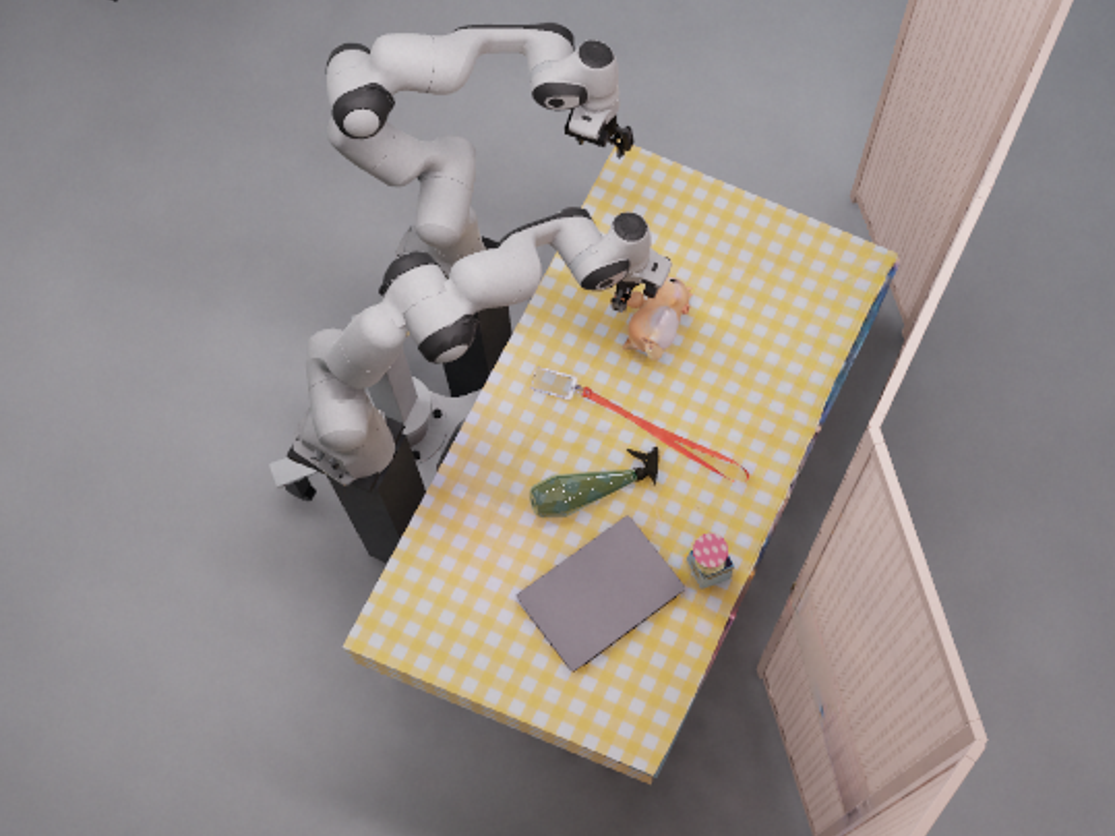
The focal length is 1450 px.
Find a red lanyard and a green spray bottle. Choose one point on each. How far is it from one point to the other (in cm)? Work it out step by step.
Red lanyard: pixel (540, 375), depth ~ 330.9 cm
Green spray bottle: pixel (574, 489), depth ~ 312.1 cm
Difference in the image plane ~ 26.5 cm
Depth difference = 330.9 - 312.1 = 18.8 cm
Total distance = sqrt(difference in the image plane**2 + depth difference**2) = sqrt(26.5**2 + 18.8**2) = 32.5 cm
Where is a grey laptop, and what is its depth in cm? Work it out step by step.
Pixel: (603, 611)
Edge pixels: (543, 635), (657, 550)
Span in the image = sqrt((657 - 543)**2 + (635 - 550)**2) = 142 px
Physical span ~ 30.5 cm
Depth = focal length * physical span / span in the image = 1450 * 30.5 / 142 = 311.4 cm
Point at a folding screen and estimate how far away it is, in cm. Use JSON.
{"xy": [874, 623], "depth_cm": 248.4}
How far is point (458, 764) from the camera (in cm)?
368.5
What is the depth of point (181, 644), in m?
3.773
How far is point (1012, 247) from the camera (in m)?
4.301
